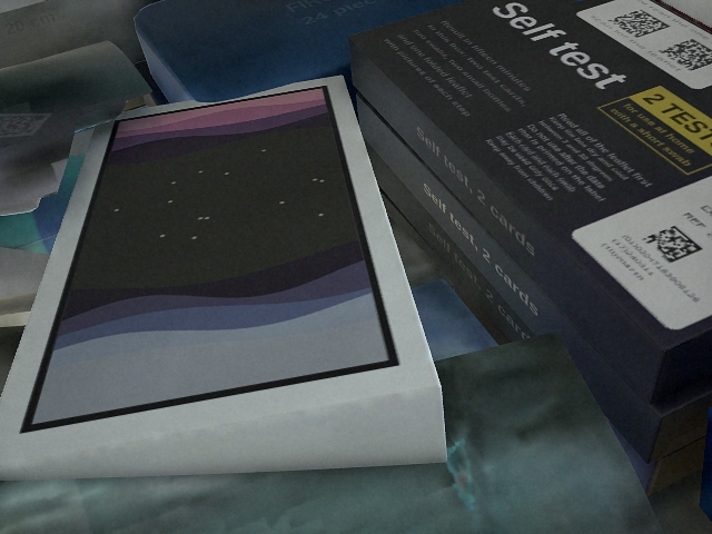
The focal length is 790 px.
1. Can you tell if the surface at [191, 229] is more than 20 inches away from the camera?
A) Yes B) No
B
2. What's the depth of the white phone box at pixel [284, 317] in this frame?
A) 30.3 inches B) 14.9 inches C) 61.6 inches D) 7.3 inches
D
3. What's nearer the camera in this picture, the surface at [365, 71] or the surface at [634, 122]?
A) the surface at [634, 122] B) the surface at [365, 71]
A
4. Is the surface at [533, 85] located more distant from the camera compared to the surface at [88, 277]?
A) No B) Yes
B
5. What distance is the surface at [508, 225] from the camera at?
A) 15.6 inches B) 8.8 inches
B
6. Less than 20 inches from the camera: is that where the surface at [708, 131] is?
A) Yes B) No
A
